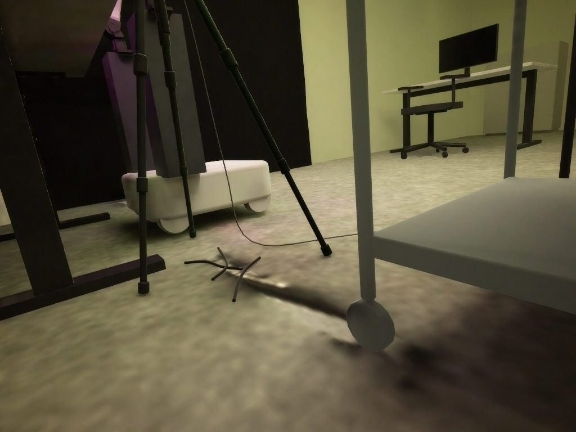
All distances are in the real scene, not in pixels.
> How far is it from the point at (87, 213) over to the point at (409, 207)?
around 1839 mm
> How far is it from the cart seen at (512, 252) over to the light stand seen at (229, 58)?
around 741 mm
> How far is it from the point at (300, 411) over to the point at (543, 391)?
around 301 mm
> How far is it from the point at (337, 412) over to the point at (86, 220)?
around 1682 mm
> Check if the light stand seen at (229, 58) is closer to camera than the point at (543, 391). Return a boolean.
false
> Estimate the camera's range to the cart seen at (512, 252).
around 355 mm
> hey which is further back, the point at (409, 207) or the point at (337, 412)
the point at (409, 207)
